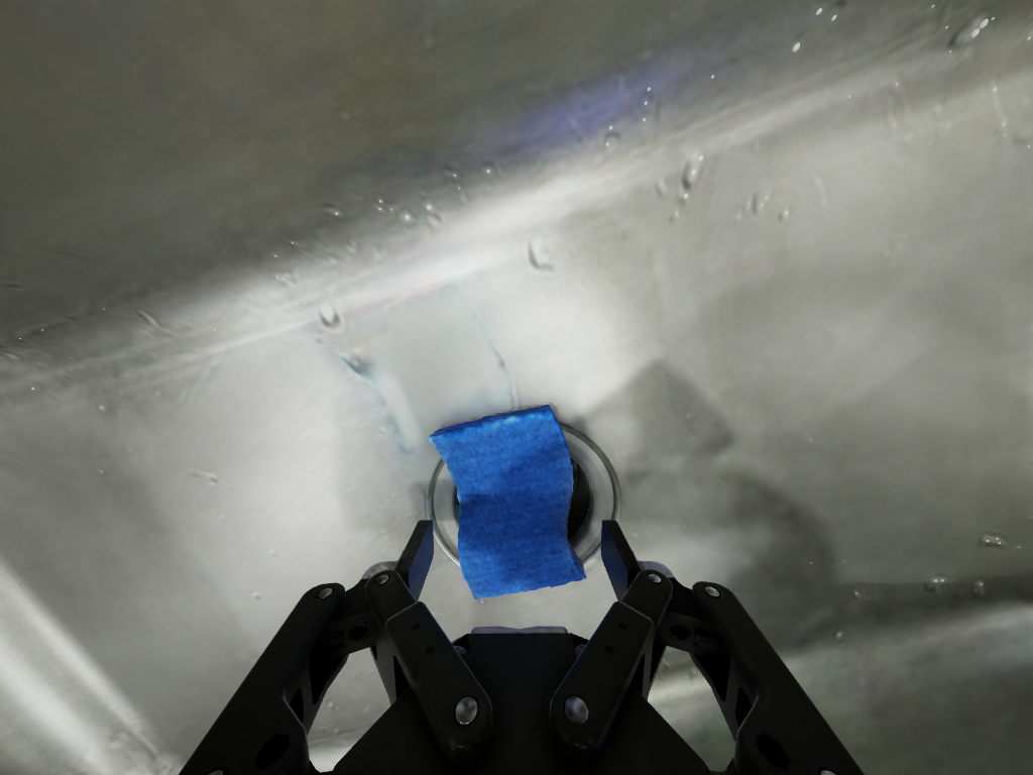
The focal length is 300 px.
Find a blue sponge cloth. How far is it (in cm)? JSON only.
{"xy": [531, 521], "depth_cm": 17.0}
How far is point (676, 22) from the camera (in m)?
0.097
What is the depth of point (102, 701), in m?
0.214
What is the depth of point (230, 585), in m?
0.198
